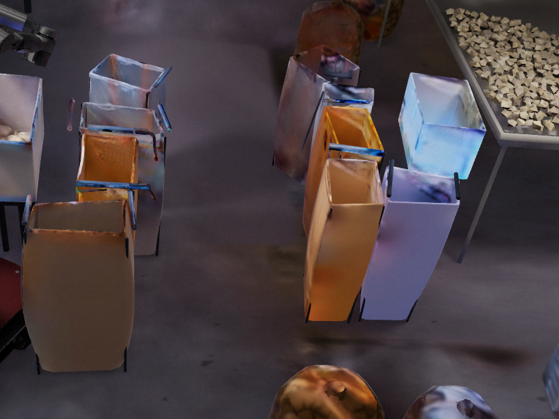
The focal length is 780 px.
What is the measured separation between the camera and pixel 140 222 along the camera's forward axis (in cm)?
317.1

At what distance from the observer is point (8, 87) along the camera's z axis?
282.9cm

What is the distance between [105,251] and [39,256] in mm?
191

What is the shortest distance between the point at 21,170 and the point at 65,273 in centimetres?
38.1

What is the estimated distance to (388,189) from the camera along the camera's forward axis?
9.035 ft

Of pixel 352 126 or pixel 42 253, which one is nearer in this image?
pixel 42 253

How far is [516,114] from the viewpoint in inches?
121.57

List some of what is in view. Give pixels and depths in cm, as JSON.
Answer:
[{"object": "tan open-topped container", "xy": [88, 297], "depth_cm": 254.6}]

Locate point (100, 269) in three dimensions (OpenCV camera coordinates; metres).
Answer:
(-0.559, 0.188, 2.486)

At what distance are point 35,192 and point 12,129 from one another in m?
0.403

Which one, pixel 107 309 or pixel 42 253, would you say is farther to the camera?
pixel 107 309

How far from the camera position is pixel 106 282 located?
2.519m

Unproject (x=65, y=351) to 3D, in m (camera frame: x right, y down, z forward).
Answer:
(-0.728, 0.485, 2.711)

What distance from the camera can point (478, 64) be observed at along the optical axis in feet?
10.999

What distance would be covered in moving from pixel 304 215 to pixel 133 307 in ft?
3.674

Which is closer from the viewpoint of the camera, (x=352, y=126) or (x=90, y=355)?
(x=90, y=355)

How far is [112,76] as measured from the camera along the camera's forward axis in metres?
3.341

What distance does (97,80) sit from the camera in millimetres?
3155
